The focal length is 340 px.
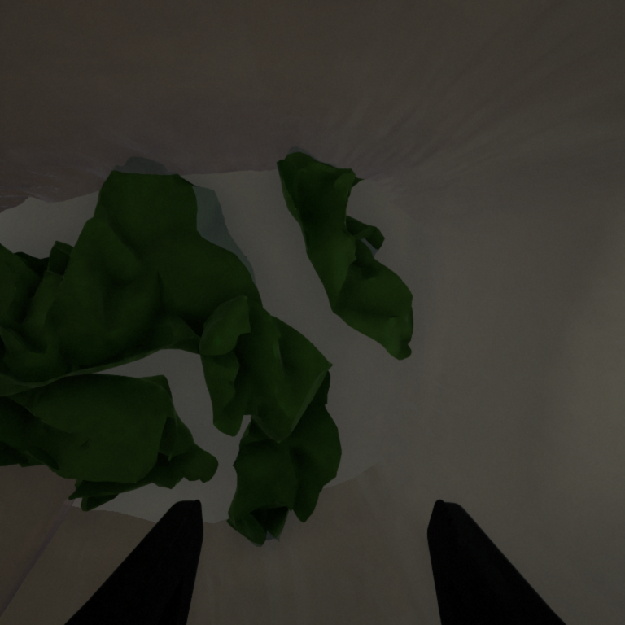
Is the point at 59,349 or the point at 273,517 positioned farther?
the point at 273,517

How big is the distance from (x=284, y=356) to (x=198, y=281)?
0.04 meters

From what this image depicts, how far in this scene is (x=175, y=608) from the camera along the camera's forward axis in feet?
0.24

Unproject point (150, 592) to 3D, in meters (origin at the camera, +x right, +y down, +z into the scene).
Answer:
(-0.029, 0.049, 0.060)

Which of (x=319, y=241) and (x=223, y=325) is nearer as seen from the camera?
(x=223, y=325)

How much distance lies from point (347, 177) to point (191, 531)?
0.319 ft

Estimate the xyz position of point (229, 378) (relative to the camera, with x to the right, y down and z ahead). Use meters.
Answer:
(-0.021, 0.017, 0.086)

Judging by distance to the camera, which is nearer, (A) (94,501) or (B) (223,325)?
(B) (223,325)

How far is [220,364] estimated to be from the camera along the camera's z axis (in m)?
0.09

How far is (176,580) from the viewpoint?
7.3 centimetres

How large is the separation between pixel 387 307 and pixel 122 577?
0.305 ft

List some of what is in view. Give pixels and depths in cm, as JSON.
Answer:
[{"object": "green paper scrap", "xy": [281, 464], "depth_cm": 12.9}]

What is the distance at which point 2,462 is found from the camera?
9.1 centimetres

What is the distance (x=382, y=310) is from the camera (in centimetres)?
11.3

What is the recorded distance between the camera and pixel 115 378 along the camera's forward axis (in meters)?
0.09

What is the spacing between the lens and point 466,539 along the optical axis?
2.90 inches

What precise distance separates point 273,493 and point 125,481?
2.08 inches

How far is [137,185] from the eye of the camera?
0.311ft
